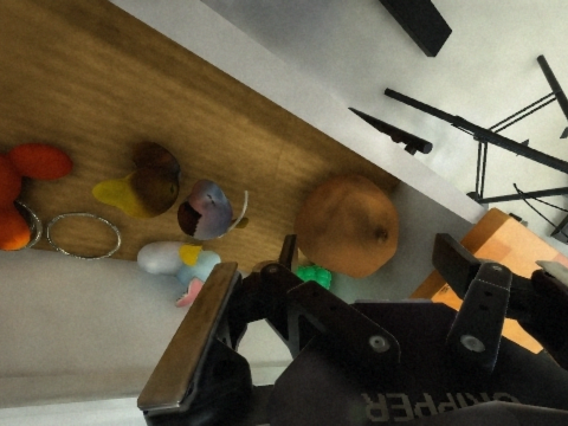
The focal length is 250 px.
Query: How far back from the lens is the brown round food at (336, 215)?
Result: Approximately 16.0 centimetres.
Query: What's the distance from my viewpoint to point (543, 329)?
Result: That's 8.9 centimetres.
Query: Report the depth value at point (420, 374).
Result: I'd estimate 6.1 centimetres.
